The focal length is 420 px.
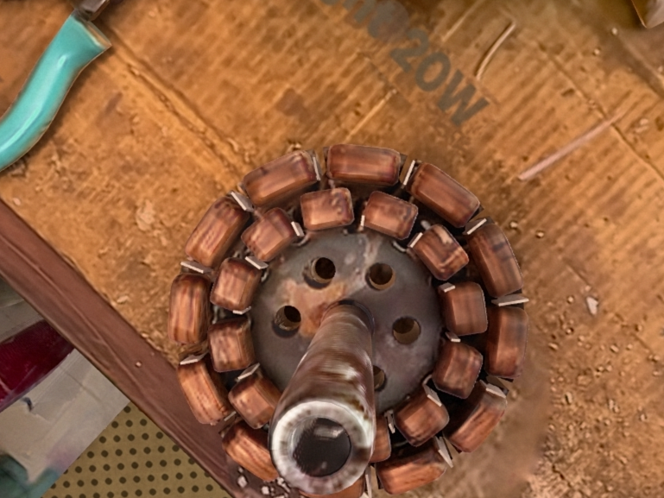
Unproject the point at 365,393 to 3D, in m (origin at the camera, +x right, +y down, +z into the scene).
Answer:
(0.006, 0.024, 0.067)

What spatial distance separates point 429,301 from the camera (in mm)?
148

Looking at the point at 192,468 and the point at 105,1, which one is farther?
the point at 192,468

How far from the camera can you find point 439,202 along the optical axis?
0.455ft

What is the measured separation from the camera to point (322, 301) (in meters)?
0.151

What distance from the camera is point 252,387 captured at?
143mm

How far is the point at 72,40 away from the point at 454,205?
17.8 centimetres

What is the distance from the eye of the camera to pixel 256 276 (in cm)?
14.6

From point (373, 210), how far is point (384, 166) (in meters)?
0.015

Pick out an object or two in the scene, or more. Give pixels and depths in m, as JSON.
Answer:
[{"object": "copper wound motor stator", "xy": [313, 440], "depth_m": 0.069}, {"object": "teal long nose pliers", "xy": [55, 83], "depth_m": 0.196}]

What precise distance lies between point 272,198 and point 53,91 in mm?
126

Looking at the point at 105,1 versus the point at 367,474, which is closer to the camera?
the point at 367,474

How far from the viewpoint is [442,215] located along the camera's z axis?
0.471 ft

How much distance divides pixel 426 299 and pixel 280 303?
53mm

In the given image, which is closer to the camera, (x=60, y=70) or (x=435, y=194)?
(x=435, y=194)

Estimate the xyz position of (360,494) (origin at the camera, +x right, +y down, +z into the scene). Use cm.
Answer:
(1.1, 8.9, 14.5)

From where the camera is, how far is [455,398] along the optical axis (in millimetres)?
148

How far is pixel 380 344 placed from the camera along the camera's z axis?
0.150 m
